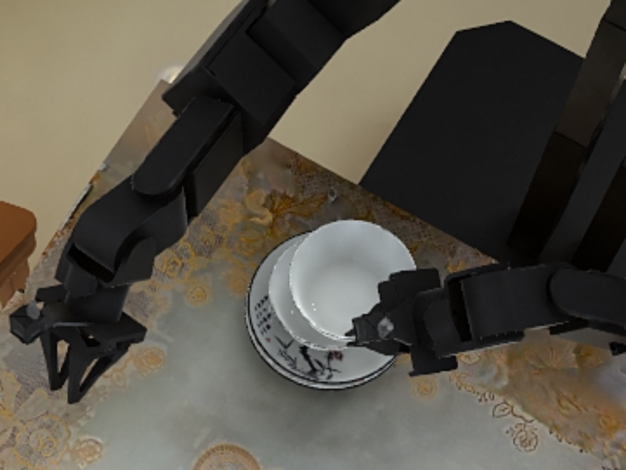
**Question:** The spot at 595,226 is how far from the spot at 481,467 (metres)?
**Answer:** 0.57 metres.

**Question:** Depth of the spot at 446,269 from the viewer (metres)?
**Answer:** 1.93 metres.

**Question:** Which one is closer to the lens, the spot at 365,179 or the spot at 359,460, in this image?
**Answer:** The spot at 359,460.

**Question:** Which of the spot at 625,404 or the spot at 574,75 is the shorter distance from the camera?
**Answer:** The spot at 625,404.

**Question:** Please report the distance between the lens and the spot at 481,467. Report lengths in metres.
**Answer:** 1.84 metres.

